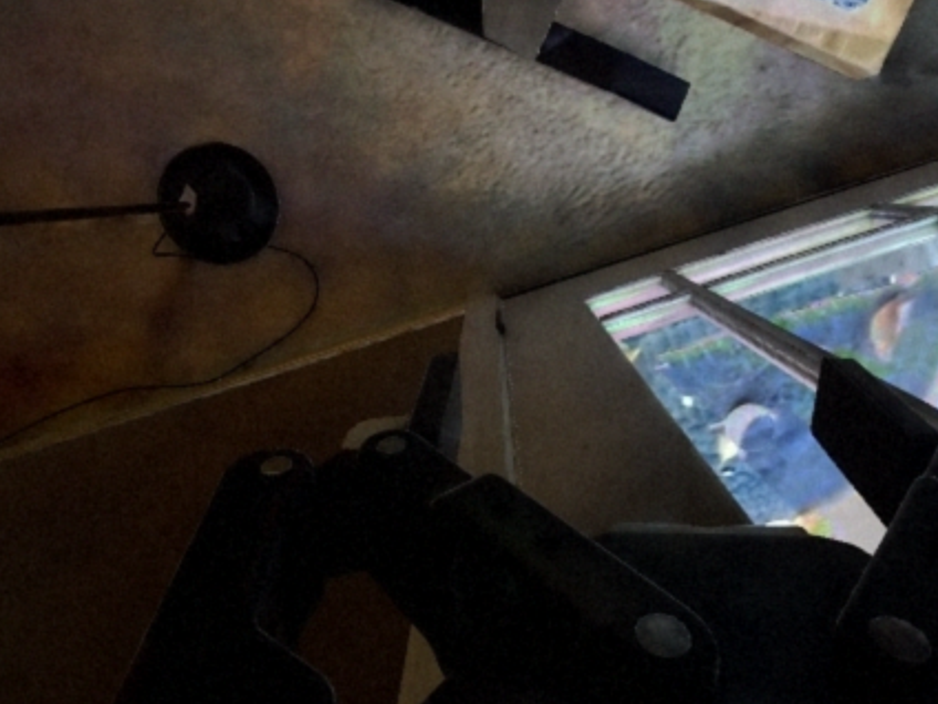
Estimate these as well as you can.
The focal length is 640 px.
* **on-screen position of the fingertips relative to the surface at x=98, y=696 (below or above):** above
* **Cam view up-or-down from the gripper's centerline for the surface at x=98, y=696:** down
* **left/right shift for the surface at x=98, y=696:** 29.3 cm left
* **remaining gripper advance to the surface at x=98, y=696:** 13.6 cm
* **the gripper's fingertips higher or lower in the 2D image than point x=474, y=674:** higher
